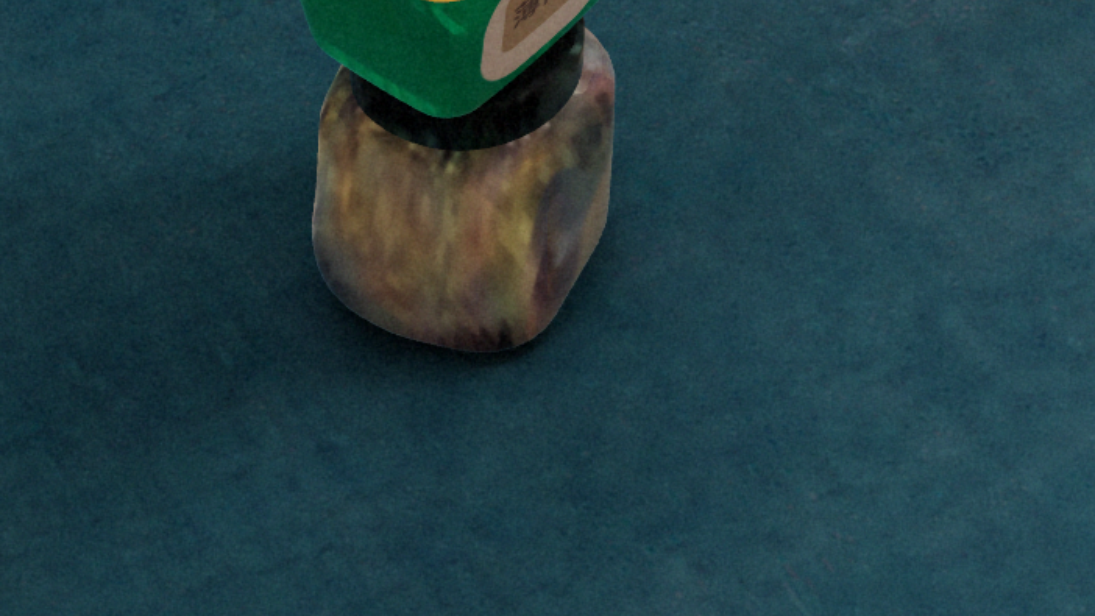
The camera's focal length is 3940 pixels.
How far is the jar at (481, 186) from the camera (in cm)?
116.6
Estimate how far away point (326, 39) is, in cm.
107.7
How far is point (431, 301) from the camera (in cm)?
112.8
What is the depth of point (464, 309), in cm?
112.6
